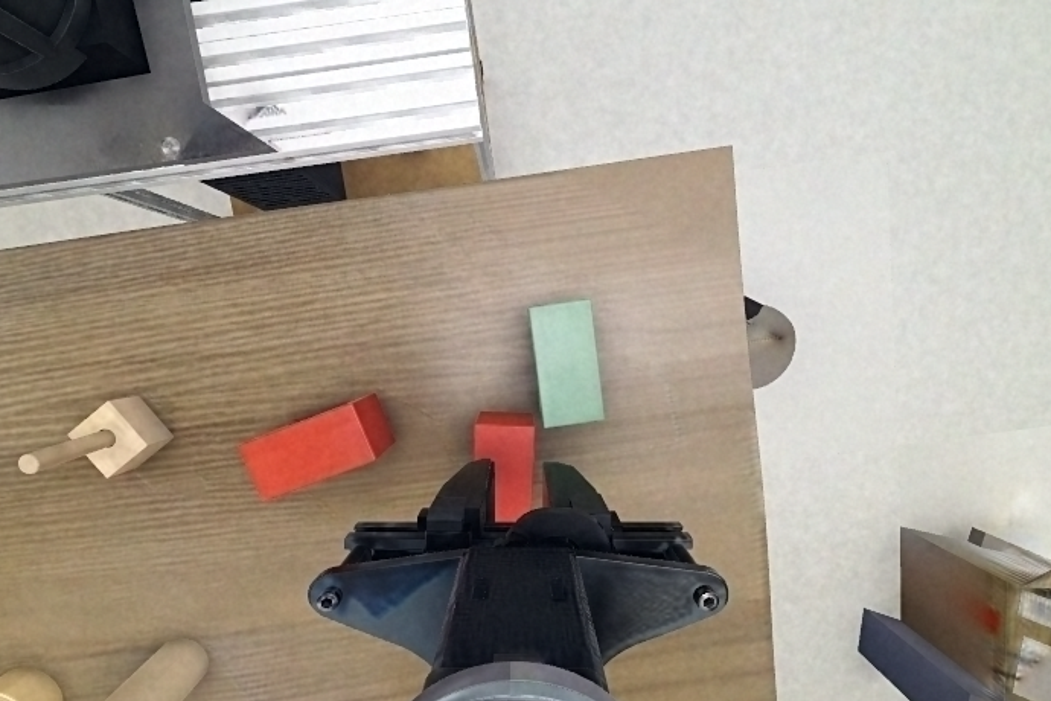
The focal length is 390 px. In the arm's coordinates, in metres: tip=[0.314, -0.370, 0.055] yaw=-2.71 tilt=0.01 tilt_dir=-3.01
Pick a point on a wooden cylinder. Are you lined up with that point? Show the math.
Wooden cylinder: at (165, 669)
Spot straight below the gripper: (519, 456)
Gap right in the image ≈ -0.194 m
Gap up in the image ≈ -0.122 m
Image right, in the arm's axes = (cos(yaw), sin(yaw)) = (cos(-2.71), sin(-2.71)) = (-0.908, -0.418)
Image up, in the arm's axes = (-sin(yaw), cos(yaw)) = (0.418, -0.908)
Move = gap right × image right + gap up × image up = -0.194 × (-0.908, -0.418) + (-0.122) × (0.418, -0.908) = (0.125, 0.192) m
New position = tip + move = (0.314, -0.370) + (0.125, 0.192) = (0.439, -0.178) m
Length of the move = √(0.125² + 0.192²) = 0.229 m
Lined up (within 0.02 m)? 0.229 ≥ 0.02, so no
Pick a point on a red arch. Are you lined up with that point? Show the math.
Red arch: at (277, 467)
Spot straight below the gripper: (519, 456)
Gap right in the image ≈ -0.118 m
Gap up in the image ≈ -0.004 m
Image right, in the arm's axes = (cos(yaw), sin(yaw)) = (cos(-2.71), sin(-2.71)) = (-0.908, -0.418)
Image up, in the arm's axes = (-sin(yaw), cos(yaw)) = (0.418, -0.908)
Move = gap right × image right + gap up × image up = -0.118 × (-0.908, -0.418) + (-0.004) × (0.418, -0.908) = (0.105, 0.053) m
New position = tip + move = (0.314, -0.370) + (0.105, 0.053) = (0.419, -0.317) m
Length of the move = √(0.105² + 0.053²) = 0.118 m
Lined up (within 0.02 m)? 0.118 ≥ 0.02, so no
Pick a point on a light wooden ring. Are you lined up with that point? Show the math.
Light wooden ring: at (34, 695)
Spot straight below the gripper: (519, 456)
Gap right in the image ≈ -0.279 m
Gap up in the image ≈ -0.147 m
Image right, in the arm's axes = (cos(yaw), sin(yaw)) = (cos(-2.71), sin(-2.71)) = (-0.908, -0.418)
Image up, in the arm's axes = (-sin(yaw), cos(yaw)) = (0.418, -0.908)
Move = gap right × image right + gap up × image up = -0.279 × (-0.908, -0.418) + (-0.147) × (0.418, -0.908) = (0.192, 0.250) m
New position = tip + move = (0.314, -0.370) + (0.192, 0.250) = (0.506, -0.120) m
Length of the move = √(0.192² + 0.250²) = 0.315 m
Lined up (within 0.02 m)? 0.315 ≥ 0.02, so no
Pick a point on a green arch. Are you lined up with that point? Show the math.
Green arch: at (575, 380)
Spot straight below the gripper: (519, 456)
Gap right in the image ≈ 0.027 m
Gap up in the image ≈ 0.038 m
Image right, in the arm's axes = (cos(yaw), sin(yaw)) = (cos(-2.71), sin(-2.71)) = (-0.908, -0.418)
Image up, in the arm's axes = (-sin(yaw), cos(yaw)) = (0.418, -0.908)
Move = gap right × image right + gap up × image up = 0.027 × (-0.908, -0.418) + 0.038 × (0.418, -0.908) = (-0.009, -0.046) m
New position = tip + move = (0.314, -0.370) + (-0.009, -0.046) = (0.305, -0.416) m
Length of the move = √((-0.009)² + (-0.046)²) = 0.047 m
Lined up (within 0.02 m)? 0.047 ≥ 0.02, so no
